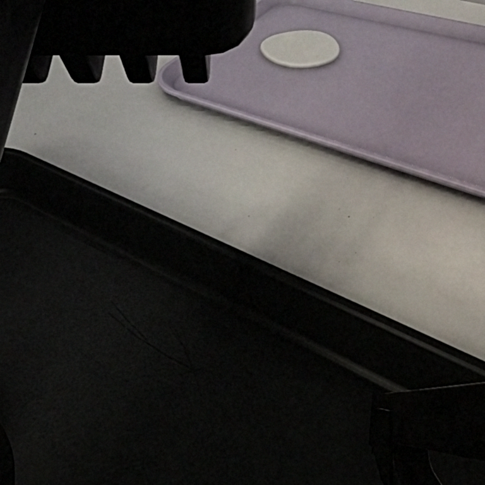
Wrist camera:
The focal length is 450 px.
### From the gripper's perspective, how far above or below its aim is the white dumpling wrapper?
20.0 cm up

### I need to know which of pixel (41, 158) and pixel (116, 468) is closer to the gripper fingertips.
pixel (116, 468)

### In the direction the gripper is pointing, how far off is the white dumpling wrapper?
26.5 cm

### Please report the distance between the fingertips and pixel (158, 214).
13.4 cm

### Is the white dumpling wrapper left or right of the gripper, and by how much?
7.3 cm right

